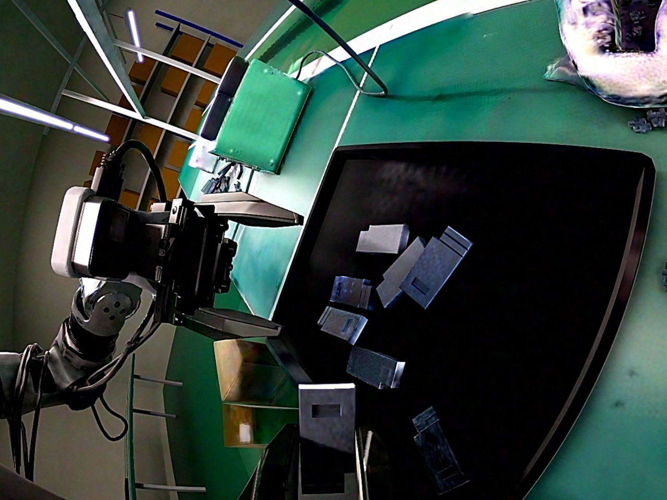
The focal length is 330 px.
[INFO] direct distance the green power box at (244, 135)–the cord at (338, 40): 26.0 centimeters
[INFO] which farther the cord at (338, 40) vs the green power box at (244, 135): the green power box
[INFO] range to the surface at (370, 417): 17.7 centimeters
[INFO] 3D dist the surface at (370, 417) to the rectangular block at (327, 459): 8.8 centimeters
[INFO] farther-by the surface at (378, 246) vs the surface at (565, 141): 8.1 centimeters
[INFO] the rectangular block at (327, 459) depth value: 9.7 centimeters
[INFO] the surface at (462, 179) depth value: 17.0 centimeters
